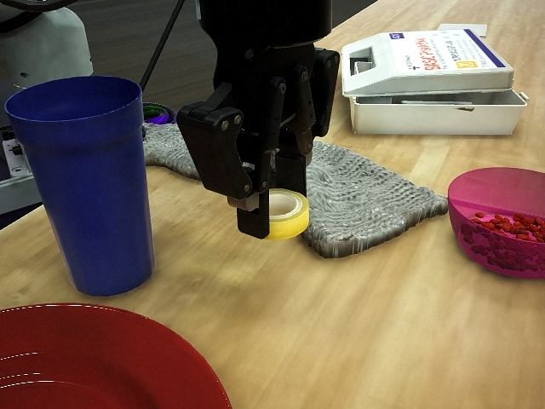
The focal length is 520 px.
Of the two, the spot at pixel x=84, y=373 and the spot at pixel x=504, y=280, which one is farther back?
Between the spot at pixel x=84, y=373 and the spot at pixel x=504, y=280, the one lying at greater depth is the spot at pixel x=504, y=280.
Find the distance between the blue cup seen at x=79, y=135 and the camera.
The camera sees the blue cup seen at x=79, y=135 at a depth of 32.1 cm.
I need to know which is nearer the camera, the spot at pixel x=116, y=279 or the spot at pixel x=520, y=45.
Measured from the camera, the closer of the spot at pixel x=116, y=279 and the spot at pixel x=520, y=45 is the spot at pixel x=116, y=279.
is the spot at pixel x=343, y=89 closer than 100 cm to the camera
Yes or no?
yes
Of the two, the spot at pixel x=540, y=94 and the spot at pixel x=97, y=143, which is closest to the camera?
Of the spot at pixel x=540, y=94 and the spot at pixel x=97, y=143, the camera is closer to the spot at pixel x=97, y=143.
